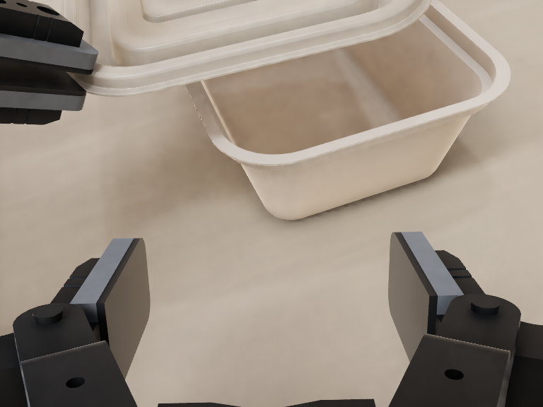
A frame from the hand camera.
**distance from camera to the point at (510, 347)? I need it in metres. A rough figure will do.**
0.10

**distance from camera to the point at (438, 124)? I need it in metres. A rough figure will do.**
0.23

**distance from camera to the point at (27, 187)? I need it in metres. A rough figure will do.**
0.29

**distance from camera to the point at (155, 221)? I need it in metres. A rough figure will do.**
0.27

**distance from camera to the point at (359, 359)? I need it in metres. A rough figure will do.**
0.22

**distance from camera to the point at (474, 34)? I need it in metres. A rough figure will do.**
0.26

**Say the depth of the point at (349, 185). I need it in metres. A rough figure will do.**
0.25

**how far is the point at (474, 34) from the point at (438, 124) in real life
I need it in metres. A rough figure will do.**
0.05

